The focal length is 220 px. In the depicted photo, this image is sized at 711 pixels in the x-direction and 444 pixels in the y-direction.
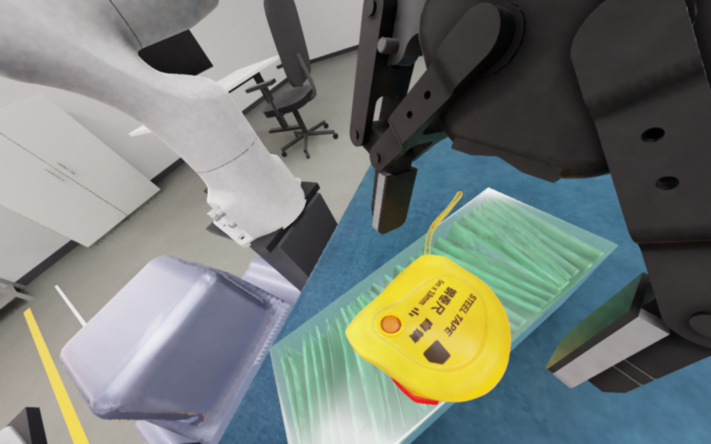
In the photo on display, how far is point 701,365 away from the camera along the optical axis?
0.530 ft

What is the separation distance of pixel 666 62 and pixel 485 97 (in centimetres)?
3.2

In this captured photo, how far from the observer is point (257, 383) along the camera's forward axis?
0.25 metres

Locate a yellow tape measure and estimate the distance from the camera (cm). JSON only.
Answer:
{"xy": [418, 334], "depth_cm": 11.0}

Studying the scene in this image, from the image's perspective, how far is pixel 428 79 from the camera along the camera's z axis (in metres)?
0.07

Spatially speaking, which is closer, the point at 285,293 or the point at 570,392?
the point at 570,392

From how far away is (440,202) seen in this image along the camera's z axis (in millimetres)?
340

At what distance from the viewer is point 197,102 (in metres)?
0.27

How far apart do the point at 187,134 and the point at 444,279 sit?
13.26 inches

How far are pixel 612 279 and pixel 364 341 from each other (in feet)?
0.85

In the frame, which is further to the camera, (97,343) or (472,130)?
(97,343)

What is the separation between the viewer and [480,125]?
6.6 cm

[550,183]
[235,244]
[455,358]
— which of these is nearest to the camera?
[455,358]

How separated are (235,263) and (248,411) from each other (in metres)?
1.44

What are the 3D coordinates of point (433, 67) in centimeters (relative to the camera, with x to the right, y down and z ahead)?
(2.3, -4.6, 6.6)

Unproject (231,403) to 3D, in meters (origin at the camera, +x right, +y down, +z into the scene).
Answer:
(-0.221, 0.324, 0.392)

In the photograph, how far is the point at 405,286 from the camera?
126 millimetres

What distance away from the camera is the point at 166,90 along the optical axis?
0.25 meters
